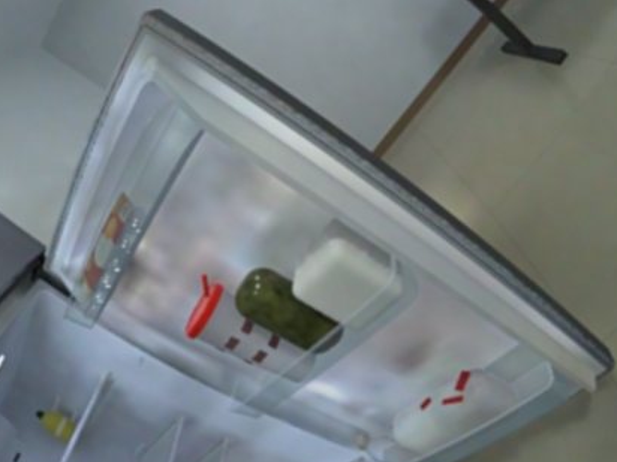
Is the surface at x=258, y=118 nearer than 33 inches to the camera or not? Yes
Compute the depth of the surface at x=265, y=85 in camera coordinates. About 20.3 inches
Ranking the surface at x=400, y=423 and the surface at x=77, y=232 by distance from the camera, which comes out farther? The surface at x=400, y=423
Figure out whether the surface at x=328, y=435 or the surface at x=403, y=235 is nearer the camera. The surface at x=403, y=235
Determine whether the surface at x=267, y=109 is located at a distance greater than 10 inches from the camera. Yes
